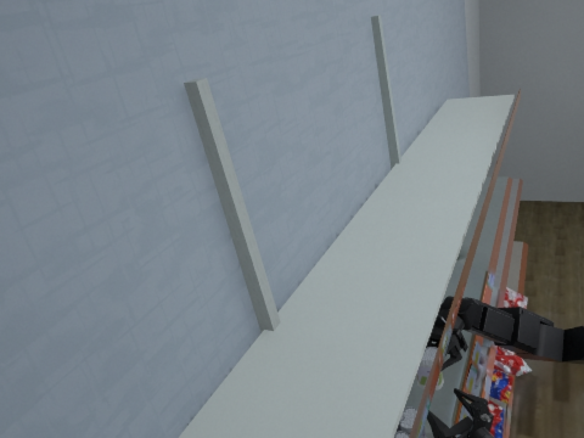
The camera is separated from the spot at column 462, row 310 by 1.081 meters.
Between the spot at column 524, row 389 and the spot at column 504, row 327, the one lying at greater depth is the spot at column 524, row 389.
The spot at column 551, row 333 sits 1.197 meters from the camera.
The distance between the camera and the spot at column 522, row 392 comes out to 2.328 meters.
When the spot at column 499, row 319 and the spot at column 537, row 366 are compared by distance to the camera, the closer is the spot at column 499, row 319.
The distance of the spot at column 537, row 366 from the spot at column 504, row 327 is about 1.613 meters.
